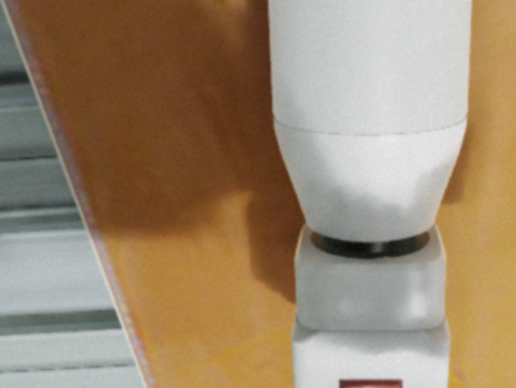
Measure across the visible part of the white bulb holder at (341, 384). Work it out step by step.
Real size ~ 4.0 cm
Opposite edges: (291, 333), (450, 333)
Size in the image = 450 - 291 = 159 px
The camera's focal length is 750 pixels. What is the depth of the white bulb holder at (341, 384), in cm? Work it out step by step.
Depth = focal length * real size / size in the image = 750 * 4.0 / 159 = 18.9 cm
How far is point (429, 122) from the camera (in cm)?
16.8
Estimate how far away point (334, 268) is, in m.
0.183
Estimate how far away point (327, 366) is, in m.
0.190
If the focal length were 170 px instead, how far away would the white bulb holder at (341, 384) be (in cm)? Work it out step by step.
Depth = focal length * real size / size in the image = 170 * 4.0 / 159 = 4.3 cm
